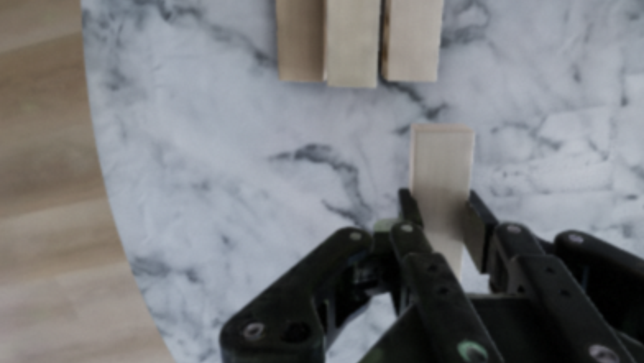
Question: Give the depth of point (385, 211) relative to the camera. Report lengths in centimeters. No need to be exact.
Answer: It's 23 cm away.

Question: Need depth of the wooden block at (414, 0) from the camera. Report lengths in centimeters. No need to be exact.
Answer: Its depth is about 15 cm.

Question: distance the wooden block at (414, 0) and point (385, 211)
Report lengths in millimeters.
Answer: I get 129 mm.

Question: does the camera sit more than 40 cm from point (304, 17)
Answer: no

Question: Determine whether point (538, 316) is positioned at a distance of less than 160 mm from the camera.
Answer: yes

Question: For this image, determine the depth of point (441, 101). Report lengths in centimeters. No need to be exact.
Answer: The depth is 20 cm.

